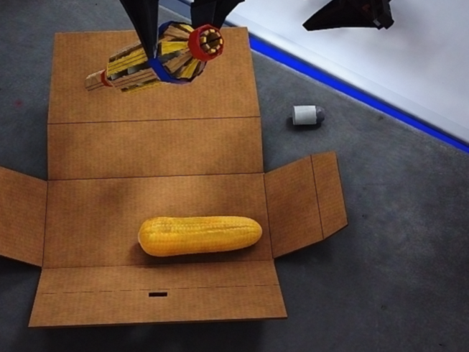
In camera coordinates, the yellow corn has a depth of 1.181m.
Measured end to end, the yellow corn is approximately 0.133m.
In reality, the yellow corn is 0.038m wide.
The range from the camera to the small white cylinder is 1.329m.
